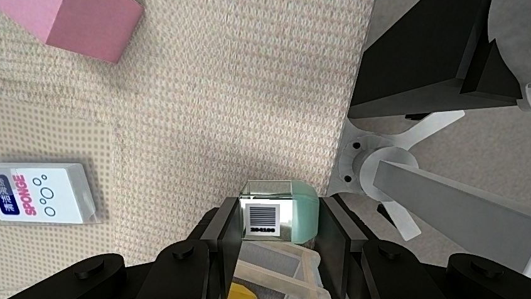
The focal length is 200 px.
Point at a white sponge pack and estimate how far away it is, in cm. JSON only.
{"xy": [66, 198], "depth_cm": 24.8}
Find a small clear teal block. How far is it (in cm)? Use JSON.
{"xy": [261, 200], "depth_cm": 8.5}
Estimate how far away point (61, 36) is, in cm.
17.1
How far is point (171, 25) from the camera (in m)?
0.22
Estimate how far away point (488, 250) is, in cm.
26.0
